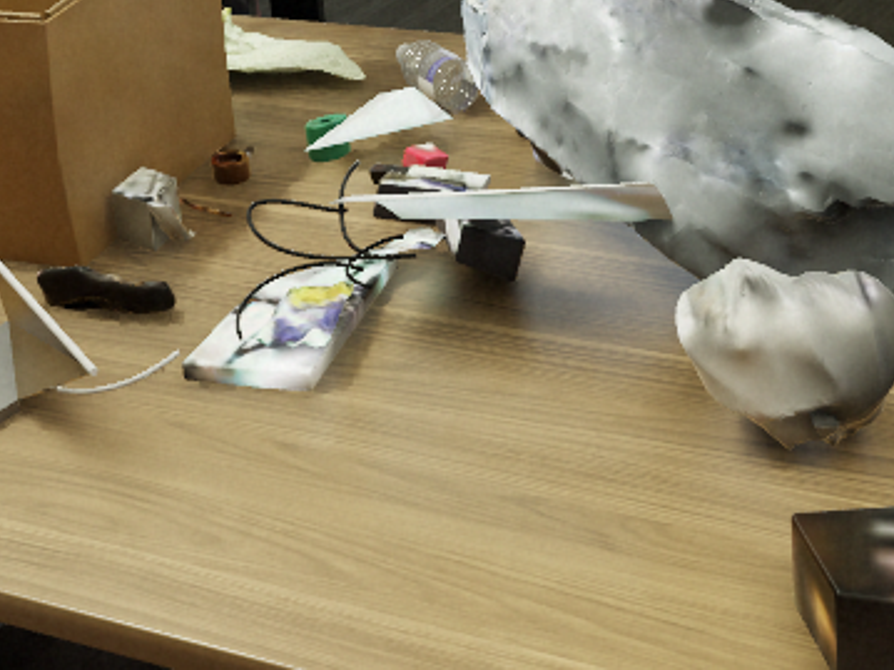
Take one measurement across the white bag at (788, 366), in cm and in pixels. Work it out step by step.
Physical size ≈ 13.3 cm
Endpoints: (780, 442), (798, 276)
Size in the image = √((798 − 780)² + (442 − 276)²) = 167 px
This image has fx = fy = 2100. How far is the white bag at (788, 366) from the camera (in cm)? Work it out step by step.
Depth = focal length × physical size / size in the image = 2100 × 13.3 / 167 = 167.2 cm
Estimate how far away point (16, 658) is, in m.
2.684
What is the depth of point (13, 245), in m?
2.121
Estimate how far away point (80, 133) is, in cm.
208.3
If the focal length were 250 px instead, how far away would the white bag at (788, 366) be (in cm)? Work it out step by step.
Depth = focal length × physical size / size in the image = 250 × 13.3 / 167 = 19.9 cm
